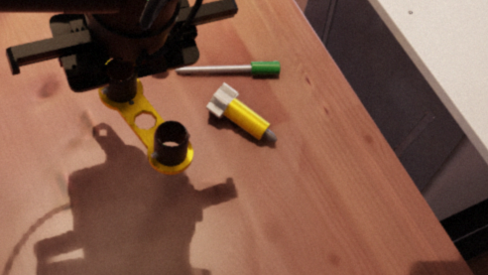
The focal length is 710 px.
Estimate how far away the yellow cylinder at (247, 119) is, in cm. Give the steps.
Physical size: about 7.5 cm
Endpoints: (214, 94), (275, 140)
Size in pixels = sqrt((275 - 214)^2 + (140 - 94)^2) = 76 px
Distance = focal length * physical size / size in pixels = 710 * 7.5 / 76 = 70.1 cm
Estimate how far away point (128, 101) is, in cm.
60.3
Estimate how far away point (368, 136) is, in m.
0.720
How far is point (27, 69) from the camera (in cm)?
70.3
